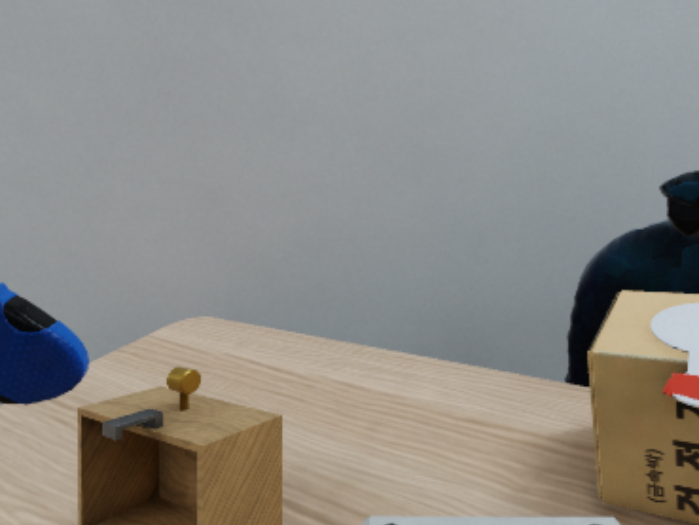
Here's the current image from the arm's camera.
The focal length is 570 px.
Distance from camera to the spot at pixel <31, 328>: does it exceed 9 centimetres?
Yes
